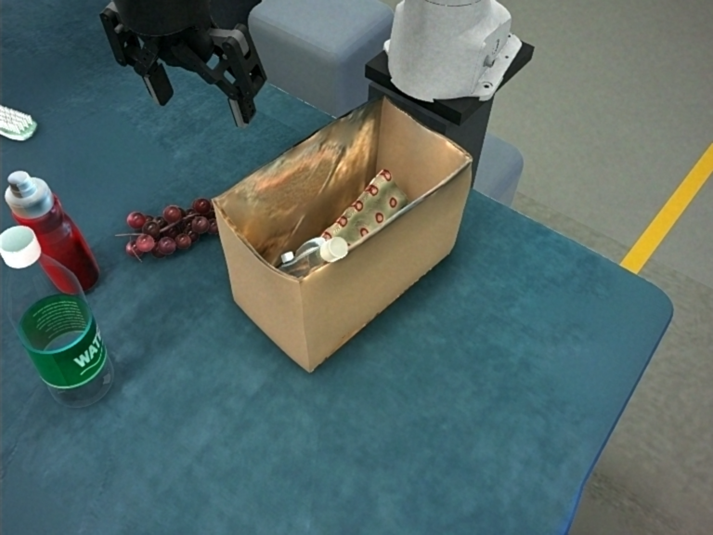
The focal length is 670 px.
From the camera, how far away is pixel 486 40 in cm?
90.5

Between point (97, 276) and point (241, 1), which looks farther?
point (241, 1)

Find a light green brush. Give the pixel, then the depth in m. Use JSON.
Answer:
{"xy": [13, 127], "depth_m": 0.897}

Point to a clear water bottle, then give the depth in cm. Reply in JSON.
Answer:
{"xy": [79, 370], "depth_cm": 61.8}

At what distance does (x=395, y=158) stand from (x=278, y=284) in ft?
0.831

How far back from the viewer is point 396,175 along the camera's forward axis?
2.610 feet

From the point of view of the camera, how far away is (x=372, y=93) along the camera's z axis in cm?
100.5

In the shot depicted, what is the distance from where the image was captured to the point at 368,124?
29.66 inches

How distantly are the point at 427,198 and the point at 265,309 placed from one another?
0.656 ft

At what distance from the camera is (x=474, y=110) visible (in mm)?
962

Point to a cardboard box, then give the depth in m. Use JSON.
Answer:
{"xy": [330, 164], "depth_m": 0.744}

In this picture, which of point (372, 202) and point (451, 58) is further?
point (451, 58)

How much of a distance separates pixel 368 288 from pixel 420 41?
38.9 cm

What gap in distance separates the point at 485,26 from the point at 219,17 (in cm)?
51.9

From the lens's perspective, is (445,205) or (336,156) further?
(336,156)

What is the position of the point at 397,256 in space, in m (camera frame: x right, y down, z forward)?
(0.043, -0.011, 0.698)

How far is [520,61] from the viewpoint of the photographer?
1.009 meters

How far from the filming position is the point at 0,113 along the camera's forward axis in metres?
0.911

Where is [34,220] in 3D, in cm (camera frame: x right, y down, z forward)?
(-31.2, -4.5, 65.1)

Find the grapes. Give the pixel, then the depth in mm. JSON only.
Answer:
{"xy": [149, 231], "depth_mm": 775}

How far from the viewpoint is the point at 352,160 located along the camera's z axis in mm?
772
